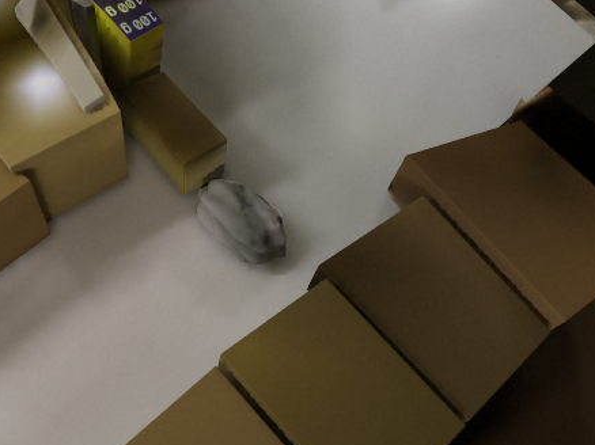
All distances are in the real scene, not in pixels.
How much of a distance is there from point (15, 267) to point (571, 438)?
141.8cm

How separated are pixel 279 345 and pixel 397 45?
31.58 inches

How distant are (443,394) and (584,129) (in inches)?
30.09

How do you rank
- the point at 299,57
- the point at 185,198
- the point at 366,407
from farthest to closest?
1. the point at 299,57
2. the point at 185,198
3. the point at 366,407

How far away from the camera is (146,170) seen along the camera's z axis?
5.260 feet

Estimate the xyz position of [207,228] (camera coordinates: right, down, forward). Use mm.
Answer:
(-175, 11, 1553)

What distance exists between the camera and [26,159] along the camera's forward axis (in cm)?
129.0

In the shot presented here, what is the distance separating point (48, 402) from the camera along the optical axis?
1416 millimetres

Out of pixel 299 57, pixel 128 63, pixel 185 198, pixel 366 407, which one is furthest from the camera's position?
pixel 299 57

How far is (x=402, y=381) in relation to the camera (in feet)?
4.451

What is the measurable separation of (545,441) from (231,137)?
1.130 meters

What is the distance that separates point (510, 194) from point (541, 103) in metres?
0.405

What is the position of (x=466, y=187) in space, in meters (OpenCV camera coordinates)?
(0.316, -0.065, 1.489)

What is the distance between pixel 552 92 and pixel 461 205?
1.699 feet

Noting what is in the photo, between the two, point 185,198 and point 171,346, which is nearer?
point 171,346

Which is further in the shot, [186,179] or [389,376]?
[186,179]

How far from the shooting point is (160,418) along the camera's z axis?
1296 millimetres

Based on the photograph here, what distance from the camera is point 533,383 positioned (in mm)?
2146

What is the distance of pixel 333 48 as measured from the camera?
177.6cm

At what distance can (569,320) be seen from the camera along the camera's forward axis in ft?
7.315

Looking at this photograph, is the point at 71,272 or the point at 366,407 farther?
the point at 71,272

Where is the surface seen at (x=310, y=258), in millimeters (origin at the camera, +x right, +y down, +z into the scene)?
(26, 70, 1582)

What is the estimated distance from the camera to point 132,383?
4.749 ft
